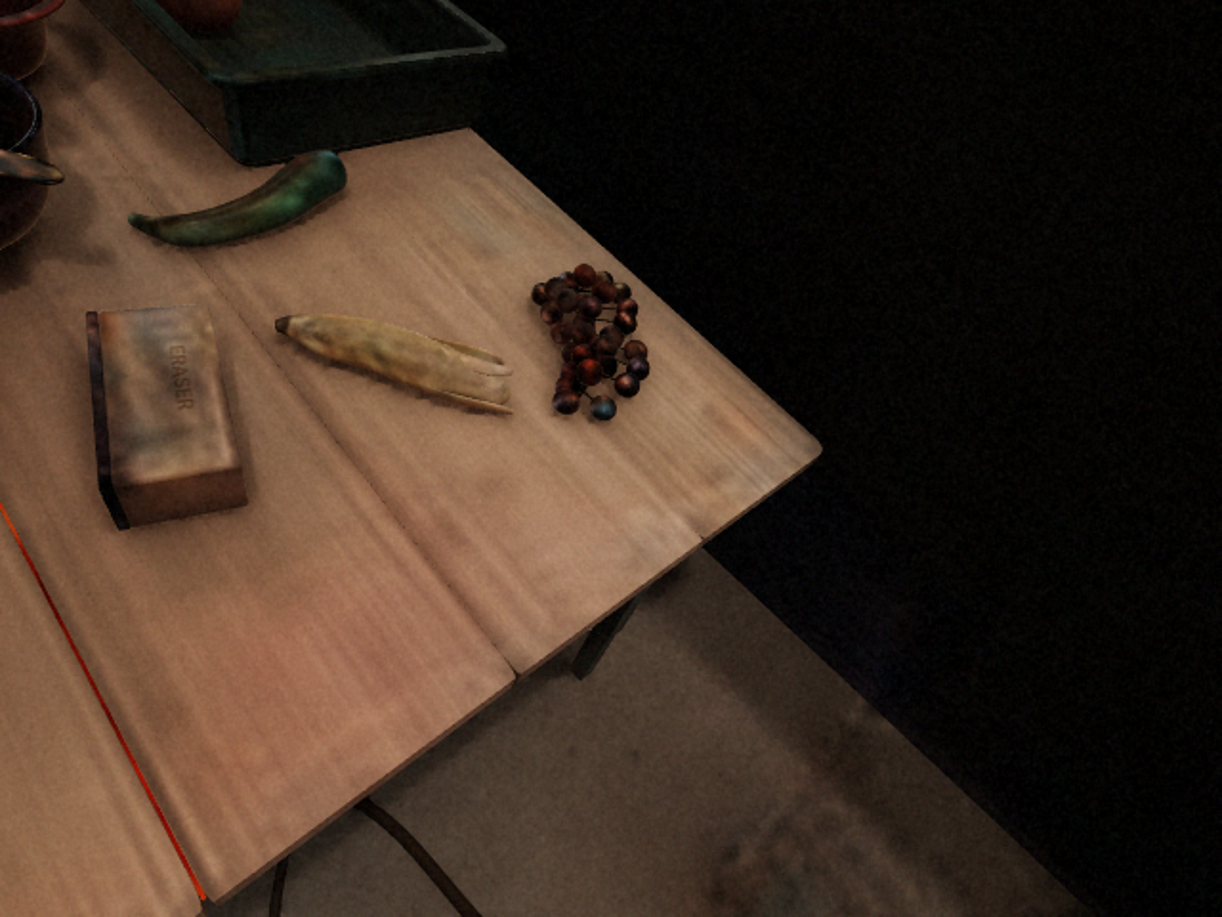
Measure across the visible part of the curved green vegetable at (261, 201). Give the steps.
True size: about 14.2 cm
Opposite edges: (154, 238), (346, 172)
Size in pixels = sqrt((346 - 154)^2 + (238 - 172)^2) = 203 px
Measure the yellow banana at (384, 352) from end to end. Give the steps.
True size: about 14.7 cm
Opposite edges: (275, 324), (509, 386)
Size in pixels = sqrt((509 - 275)^2 + (386 - 324)^2) = 242 px
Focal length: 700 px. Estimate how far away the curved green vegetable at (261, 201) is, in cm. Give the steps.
Depth = focal length * true size / size in pixels = 700 * 14.2 / 203 = 49.0 cm
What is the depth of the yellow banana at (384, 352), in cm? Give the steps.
Depth = focal length * true size / size in pixels = 700 * 14.7 / 242 = 42.5 cm
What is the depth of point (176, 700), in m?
0.306
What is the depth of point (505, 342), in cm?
50.0
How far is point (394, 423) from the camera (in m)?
0.430
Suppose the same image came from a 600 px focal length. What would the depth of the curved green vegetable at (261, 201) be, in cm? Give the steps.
Depth = focal length * true size / size in pixels = 600 * 14.2 / 203 = 42.0 cm
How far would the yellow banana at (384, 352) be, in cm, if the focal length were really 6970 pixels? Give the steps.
Depth = focal length * true size / size in pixels = 6970 * 14.7 / 242 = 423.4 cm
